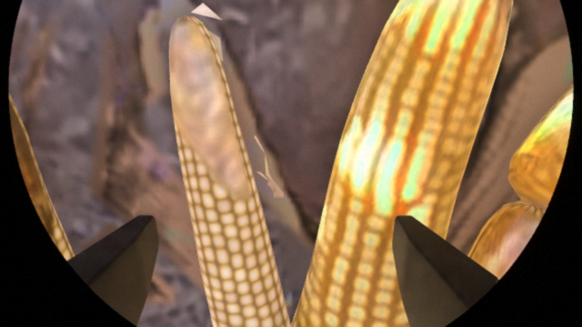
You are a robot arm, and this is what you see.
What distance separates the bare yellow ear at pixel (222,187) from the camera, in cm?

Somewhere near 19 cm.

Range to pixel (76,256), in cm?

10 cm or so.

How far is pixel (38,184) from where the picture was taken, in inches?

Its depth is about 8 in.

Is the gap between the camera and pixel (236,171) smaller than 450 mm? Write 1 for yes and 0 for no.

1

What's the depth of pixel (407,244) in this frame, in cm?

11 cm from the camera.

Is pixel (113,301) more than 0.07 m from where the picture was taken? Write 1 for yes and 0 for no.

1

